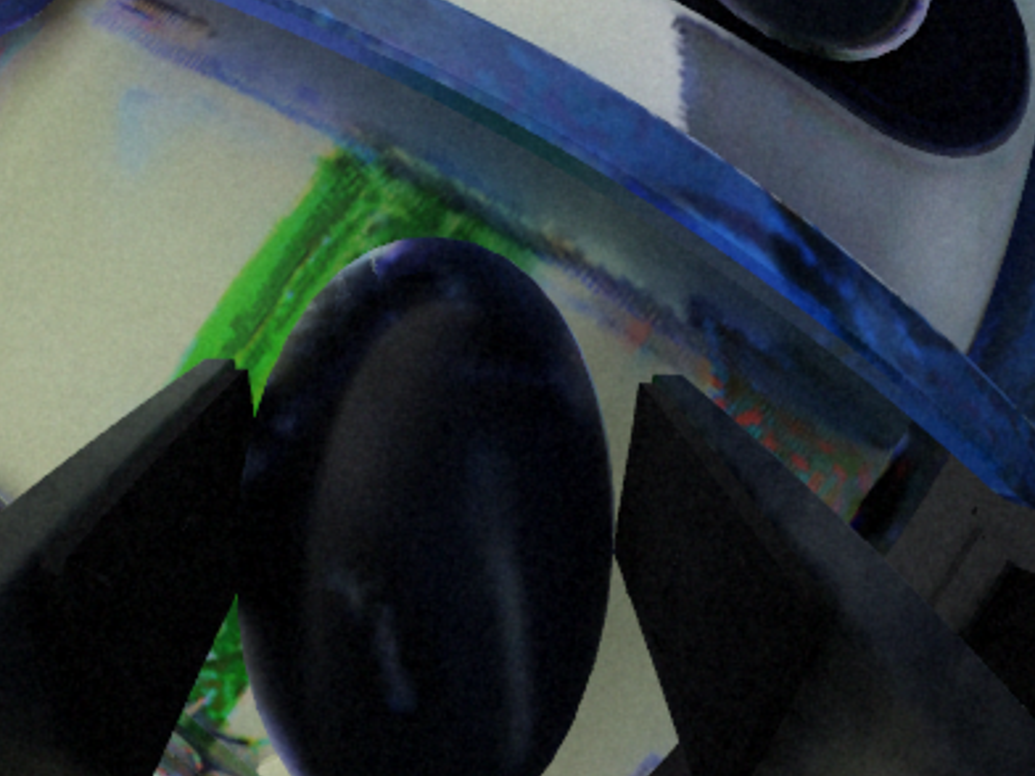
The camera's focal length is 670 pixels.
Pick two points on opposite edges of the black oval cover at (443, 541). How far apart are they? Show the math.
Real span ≈ 4.2 cm
Opposite edges: (235, 541), (615, 541)
Span in pixels = 615 - 235 = 380 px
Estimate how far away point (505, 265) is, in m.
0.07
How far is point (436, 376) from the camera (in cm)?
6.5
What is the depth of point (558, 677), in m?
0.07
